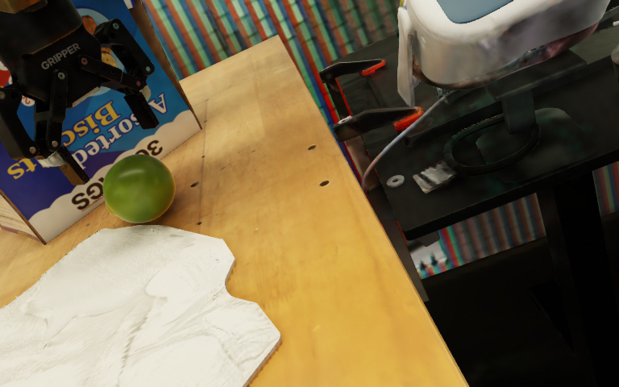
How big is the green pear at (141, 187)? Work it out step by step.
Real size ~ 6.5 cm
Opposite edges: (104, 195), (174, 181)
Size in the image = sqrt((174 - 104)**2 + (195 - 181)**2) = 71 px
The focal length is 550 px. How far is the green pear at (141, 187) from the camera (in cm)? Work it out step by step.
Distance = focal length * real size / size in the image = 550 * 6.5 / 71 = 50.4 cm
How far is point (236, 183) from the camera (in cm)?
53.4
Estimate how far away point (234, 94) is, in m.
0.801
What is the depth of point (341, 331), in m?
0.306
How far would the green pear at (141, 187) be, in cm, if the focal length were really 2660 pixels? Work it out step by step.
Distance = focal length * real size / size in the image = 2660 * 6.5 / 71 = 243.5 cm
